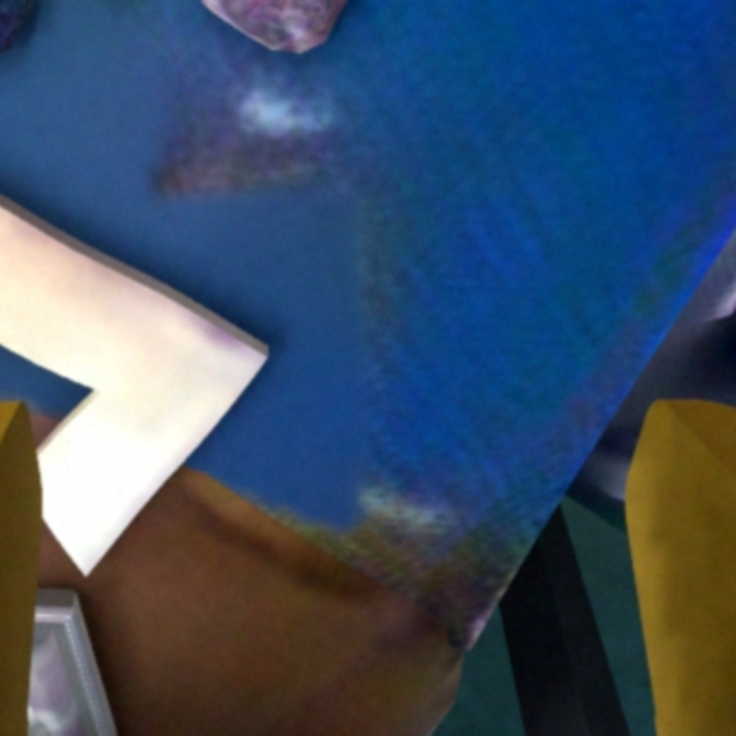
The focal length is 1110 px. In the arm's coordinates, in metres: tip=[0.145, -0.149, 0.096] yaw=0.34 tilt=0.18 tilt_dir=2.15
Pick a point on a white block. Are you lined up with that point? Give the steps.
White block: pixel (135, 337)
Where the gripper would land: (322, 57)
Error right in the image ≈ -0.036 m
Error up in the image ≈ -0.056 m
Image right, in the arm's axes = (cos(yaw), sin(yaw)) = (cos(0.34), sin(0.34)) = (0.943, 0.333)
Image up, in the arm's axes = (-sin(yaw), cos(yaw)) = (-0.333, 0.943)
Move = error right × image right + error up × image up = -0.036 × (0.943, 0.333) + (-0.056) × (-0.333, 0.943) = (-0.015, -0.065) m
Target = tip + move = (0.145, -0.149) + (-0.015, -0.065) = (0.130, -0.214) m
Distance to move = √((-0.015)² + (-0.065)²) = 0.067 m
Lined up (within 0.02 m)? 0.067 ≥ 0.02, so no
